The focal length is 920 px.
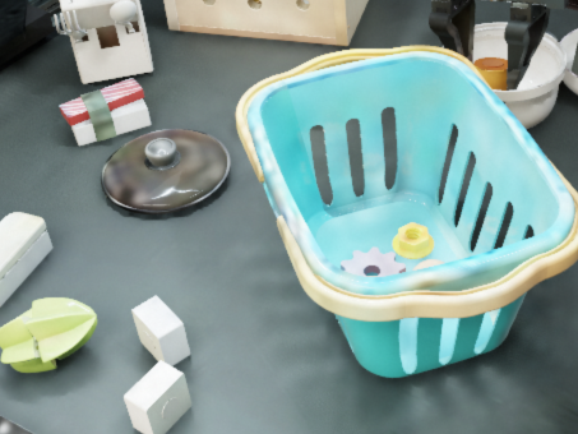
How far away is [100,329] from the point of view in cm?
71.9

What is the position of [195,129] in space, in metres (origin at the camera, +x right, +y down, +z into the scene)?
(-0.090, -0.085, 0.898)

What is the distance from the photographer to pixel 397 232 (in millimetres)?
766

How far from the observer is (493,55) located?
91.1 centimetres

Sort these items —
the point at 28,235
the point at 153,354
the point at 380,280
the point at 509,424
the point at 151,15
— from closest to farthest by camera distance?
the point at 380,280 < the point at 509,424 < the point at 153,354 < the point at 28,235 < the point at 151,15

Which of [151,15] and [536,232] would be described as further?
[151,15]

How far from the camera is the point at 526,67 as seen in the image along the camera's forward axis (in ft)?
2.677

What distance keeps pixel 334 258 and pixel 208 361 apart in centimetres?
13.7

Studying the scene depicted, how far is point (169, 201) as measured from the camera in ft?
2.640

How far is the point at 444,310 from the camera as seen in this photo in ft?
1.778

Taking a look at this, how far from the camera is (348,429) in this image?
0.632m

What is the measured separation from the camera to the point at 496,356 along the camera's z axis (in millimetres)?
666

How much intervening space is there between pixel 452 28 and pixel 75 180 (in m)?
0.368

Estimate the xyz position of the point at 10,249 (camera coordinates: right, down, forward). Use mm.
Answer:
(-221, 26, 744)

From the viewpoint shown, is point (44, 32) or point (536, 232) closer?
point (536, 232)

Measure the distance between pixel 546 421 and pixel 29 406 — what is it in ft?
1.196

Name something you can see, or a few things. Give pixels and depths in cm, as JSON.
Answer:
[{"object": "blue basket", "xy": [457, 309], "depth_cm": 54.0}, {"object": "toy sushi", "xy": [137, 116], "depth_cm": 89.5}, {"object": "smoked pot lid", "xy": [180, 160], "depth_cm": 83.5}, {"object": "green toy vegetable", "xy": [24, 345], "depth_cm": 67.4}]

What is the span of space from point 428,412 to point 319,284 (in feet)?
0.476
